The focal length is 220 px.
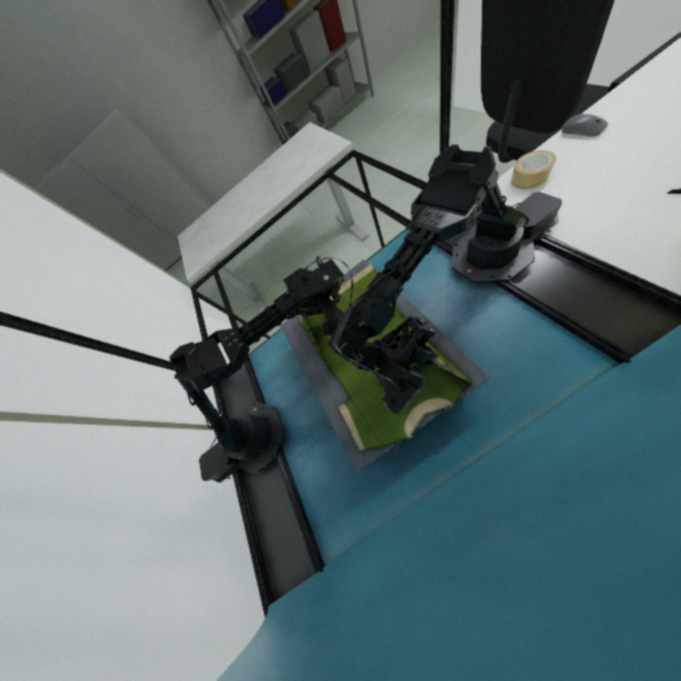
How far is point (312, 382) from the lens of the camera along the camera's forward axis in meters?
0.637

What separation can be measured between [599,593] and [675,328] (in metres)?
0.663

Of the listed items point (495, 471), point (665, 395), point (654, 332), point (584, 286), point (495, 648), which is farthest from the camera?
point (584, 286)

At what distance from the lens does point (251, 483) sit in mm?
705

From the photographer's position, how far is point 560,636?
121 mm

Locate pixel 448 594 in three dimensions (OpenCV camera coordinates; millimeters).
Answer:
(102, 239, 211)

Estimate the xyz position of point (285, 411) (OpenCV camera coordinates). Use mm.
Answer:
(-185, 238, 755)

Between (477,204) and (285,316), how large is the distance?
0.375 m

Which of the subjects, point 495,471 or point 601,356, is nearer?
point 495,471

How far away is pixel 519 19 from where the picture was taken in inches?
31.74

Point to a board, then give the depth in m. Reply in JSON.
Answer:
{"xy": [325, 384], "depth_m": 0.619}

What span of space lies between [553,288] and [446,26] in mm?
656

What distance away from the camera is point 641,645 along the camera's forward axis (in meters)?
0.098

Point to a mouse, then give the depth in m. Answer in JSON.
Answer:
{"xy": [581, 120], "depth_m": 0.719}

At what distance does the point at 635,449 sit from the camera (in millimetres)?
226

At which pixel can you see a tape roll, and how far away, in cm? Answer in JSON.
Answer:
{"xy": [530, 160], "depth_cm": 73.6}

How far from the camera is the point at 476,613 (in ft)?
0.560

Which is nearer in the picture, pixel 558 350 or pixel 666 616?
pixel 666 616

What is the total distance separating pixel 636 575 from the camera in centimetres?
12.4

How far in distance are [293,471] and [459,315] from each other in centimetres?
67.6
